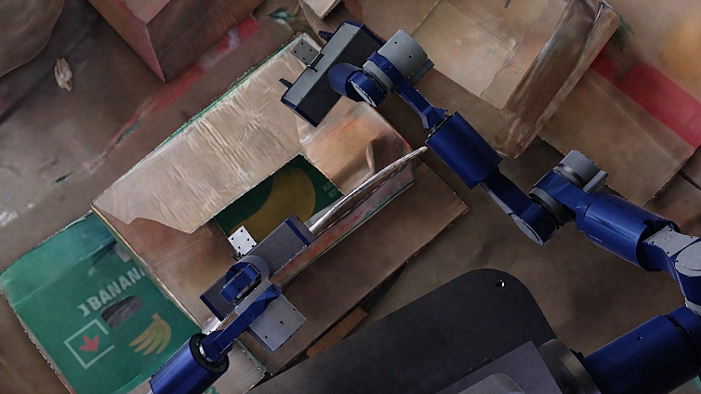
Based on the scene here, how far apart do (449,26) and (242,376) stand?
68.5 cm

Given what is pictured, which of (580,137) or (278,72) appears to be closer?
(278,72)

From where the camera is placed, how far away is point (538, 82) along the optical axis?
2024 millimetres

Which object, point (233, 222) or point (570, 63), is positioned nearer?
point (570, 63)

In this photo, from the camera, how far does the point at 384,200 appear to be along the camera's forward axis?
217.6 cm

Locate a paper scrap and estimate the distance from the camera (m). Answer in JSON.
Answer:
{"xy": [63, 83], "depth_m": 2.299}

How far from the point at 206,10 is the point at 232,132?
0.782 feet

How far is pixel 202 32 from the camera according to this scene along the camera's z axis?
7.397 feet

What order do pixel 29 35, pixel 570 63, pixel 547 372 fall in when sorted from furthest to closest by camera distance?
pixel 29 35, pixel 570 63, pixel 547 372

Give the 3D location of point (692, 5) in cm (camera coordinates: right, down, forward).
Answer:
(56.1, -31.5, 223.0)

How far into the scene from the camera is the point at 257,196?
2.219 metres

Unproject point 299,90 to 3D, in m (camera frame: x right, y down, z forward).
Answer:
(-0.072, -0.152, 1.938)

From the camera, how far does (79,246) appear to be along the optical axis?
2.222 m

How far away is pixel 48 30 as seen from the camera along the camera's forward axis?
7.380 feet

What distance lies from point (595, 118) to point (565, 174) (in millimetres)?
523

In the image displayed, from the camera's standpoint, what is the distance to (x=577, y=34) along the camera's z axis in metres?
2.009

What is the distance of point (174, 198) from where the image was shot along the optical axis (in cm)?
205.4

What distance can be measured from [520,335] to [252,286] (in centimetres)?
47.2
